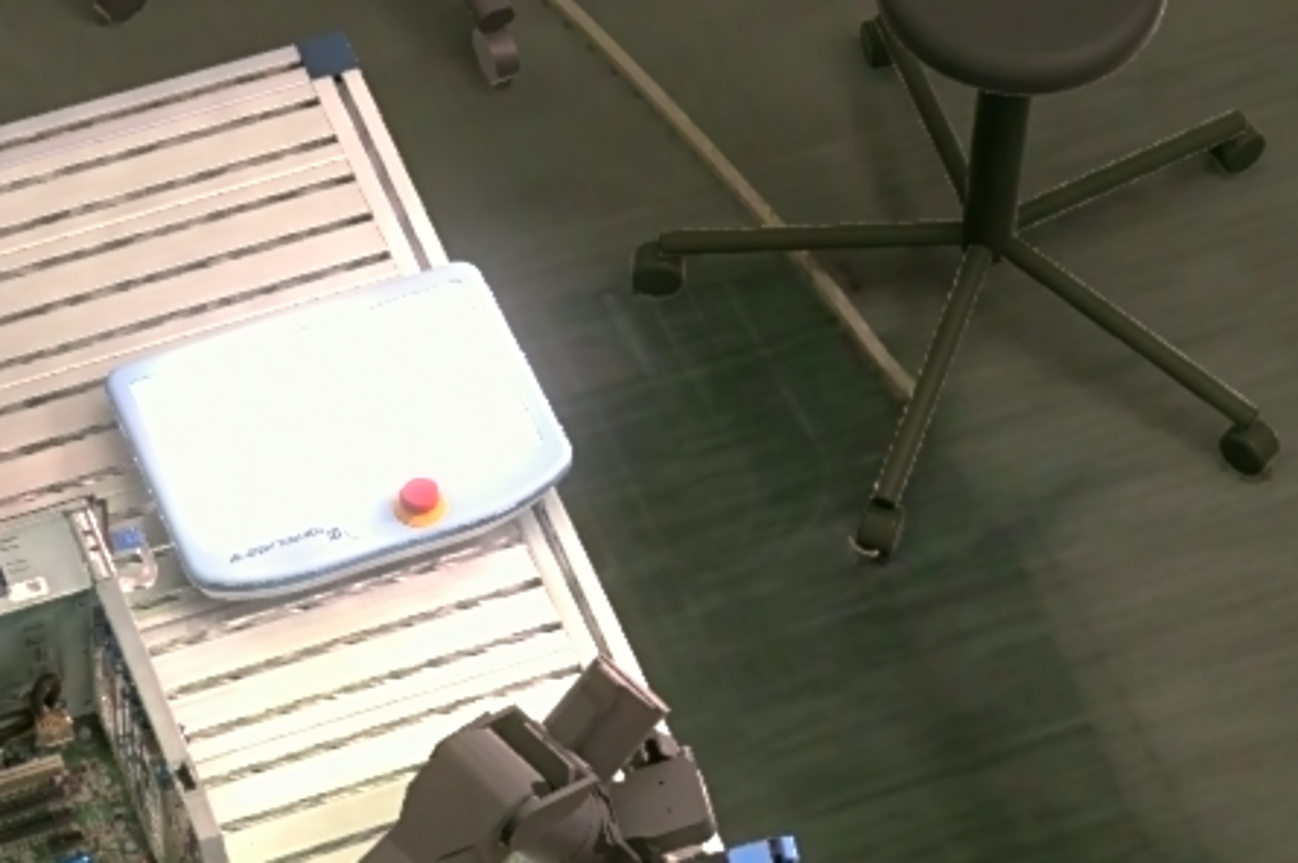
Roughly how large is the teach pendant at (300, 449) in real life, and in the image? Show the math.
Real size ~ 29.5 cm
Edges: (152, 496), (533, 377)
Size in pixels = sqrt((533 - 152)**2 + (496 - 377)**2) = 399 px
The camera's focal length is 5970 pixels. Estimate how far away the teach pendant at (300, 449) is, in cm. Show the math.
Depth = focal length * real size / size in pixels = 5970 * 29.5 / 399 = 441.4 cm
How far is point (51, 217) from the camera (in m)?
4.53
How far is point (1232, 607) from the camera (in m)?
5.35
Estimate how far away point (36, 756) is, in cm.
417.9
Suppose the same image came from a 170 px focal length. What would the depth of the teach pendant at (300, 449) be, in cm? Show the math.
Depth = focal length * real size / size in pixels = 170 * 29.5 / 399 = 12.6 cm
